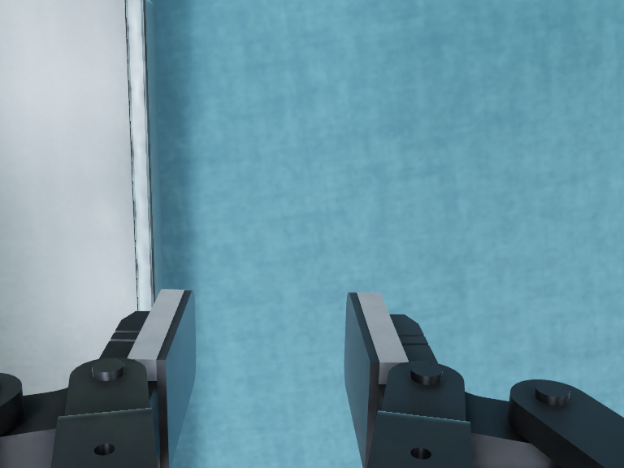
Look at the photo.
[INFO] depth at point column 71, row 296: 260mm
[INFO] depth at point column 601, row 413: 111mm
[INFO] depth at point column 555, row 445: 106mm
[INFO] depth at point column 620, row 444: 103mm
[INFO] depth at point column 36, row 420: 113mm
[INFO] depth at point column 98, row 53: 237mm
